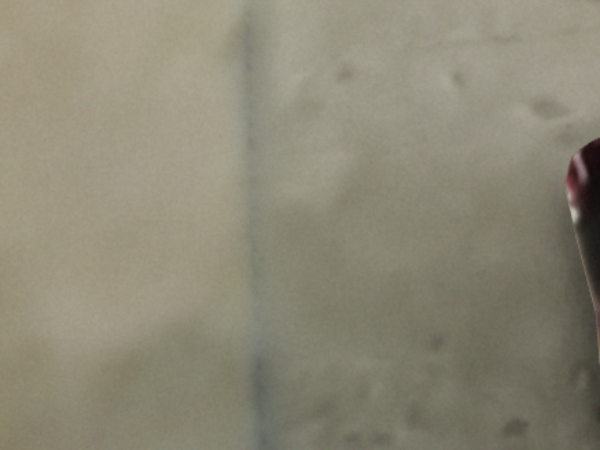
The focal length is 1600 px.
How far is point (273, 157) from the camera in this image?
0.278m

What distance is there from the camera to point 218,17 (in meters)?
0.290

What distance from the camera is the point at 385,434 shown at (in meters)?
0.258

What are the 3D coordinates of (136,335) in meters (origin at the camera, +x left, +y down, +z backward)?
(0.027, 0.018, -0.268)

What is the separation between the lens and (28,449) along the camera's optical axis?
26.3cm

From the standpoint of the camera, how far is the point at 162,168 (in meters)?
0.279

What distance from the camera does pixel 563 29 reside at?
0.926 ft

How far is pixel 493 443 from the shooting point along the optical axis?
0.838 feet

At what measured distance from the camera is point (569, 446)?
254 millimetres

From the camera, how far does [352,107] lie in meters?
0.280
